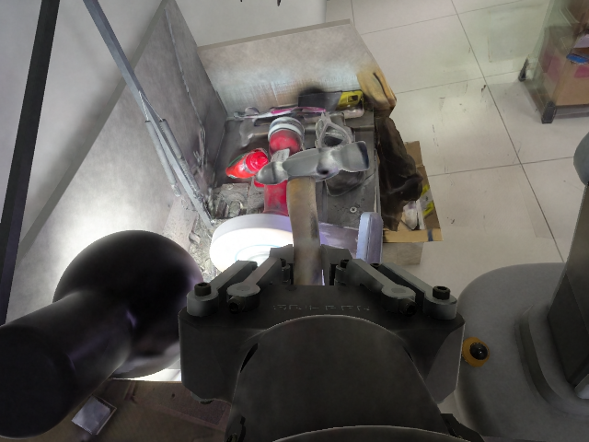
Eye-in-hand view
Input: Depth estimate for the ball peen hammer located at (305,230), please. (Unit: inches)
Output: Approx. 9.2 inches.
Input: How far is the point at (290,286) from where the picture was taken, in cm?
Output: Approx. 14.1 centimetres.
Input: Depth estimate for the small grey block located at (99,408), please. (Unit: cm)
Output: Approx. 24.9 centimetres.
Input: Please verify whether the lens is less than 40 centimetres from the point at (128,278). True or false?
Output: True.
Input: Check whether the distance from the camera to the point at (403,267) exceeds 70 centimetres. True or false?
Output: True.
